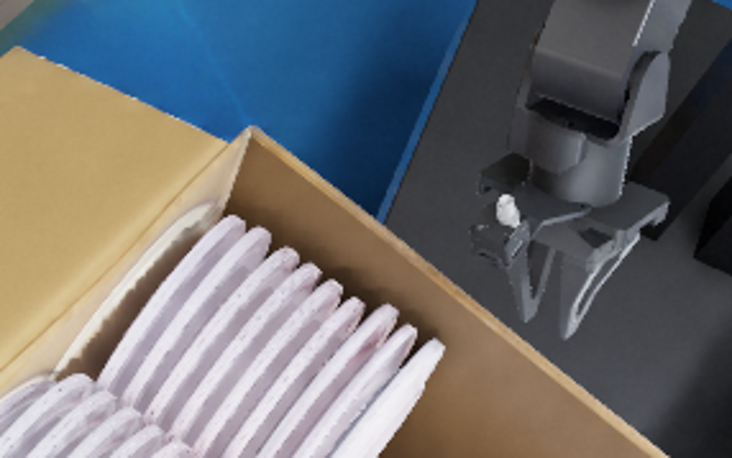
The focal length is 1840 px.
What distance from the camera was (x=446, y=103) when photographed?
2024mm

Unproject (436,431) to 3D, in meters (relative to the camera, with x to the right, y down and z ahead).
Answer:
(0.055, 0.158, 1.442)

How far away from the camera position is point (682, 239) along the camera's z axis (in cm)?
201.7

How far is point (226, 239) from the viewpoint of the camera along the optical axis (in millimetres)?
1316

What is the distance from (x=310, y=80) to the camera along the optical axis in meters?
2.29

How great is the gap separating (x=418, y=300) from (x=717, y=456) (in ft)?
2.34

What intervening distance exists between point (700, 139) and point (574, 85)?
78.8cm

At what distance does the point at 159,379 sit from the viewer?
1261 millimetres

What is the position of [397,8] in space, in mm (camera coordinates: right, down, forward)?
(41, -285, 2374)

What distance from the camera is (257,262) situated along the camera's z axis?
137.8 cm

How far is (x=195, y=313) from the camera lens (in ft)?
4.12

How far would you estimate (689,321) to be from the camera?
1.97 metres

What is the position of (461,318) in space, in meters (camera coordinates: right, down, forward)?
(0.066, 0.062, 1.274)

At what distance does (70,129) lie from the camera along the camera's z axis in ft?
4.25
